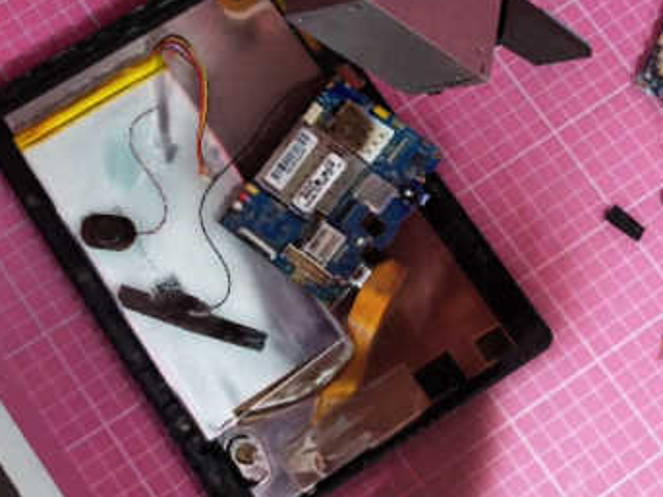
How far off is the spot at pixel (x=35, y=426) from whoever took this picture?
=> around 30.5 inches
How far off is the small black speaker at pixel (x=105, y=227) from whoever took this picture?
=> around 31.0 inches
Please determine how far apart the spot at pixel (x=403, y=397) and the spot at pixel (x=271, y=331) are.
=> around 2.6 inches
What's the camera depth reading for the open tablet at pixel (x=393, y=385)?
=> around 31.0 inches
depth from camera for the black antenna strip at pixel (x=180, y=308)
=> around 30.8 inches
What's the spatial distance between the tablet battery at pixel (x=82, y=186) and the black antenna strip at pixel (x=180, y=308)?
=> around 2.9 inches
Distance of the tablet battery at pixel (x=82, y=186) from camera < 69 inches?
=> yes
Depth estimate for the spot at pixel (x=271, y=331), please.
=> around 30.9 inches
